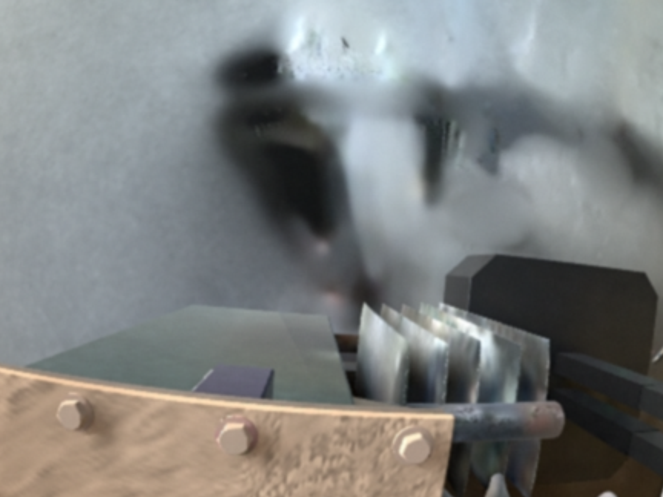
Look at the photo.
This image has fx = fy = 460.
* **closest to lens, point (533, 313) or point (283, 414):** point (283, 414)
* **camera range to point (16, 382) (millimetres):** 223
* **measured distance point (493, 460) to point (118, 491) (millimetres):** 509
* **farther object (point (493, 460) | point (118, 491)):** point (493, 460)
* **point (649, 324) → point (301, 473) length (millimetres):** 1242
* **3D dist point (533, 313) to point (16, 382) (millimetres):** 1080
* **measured depth of point (301, 473) (millimetres):** 229
* **point (649, 324) z distance from camera (millimetres):** 1062
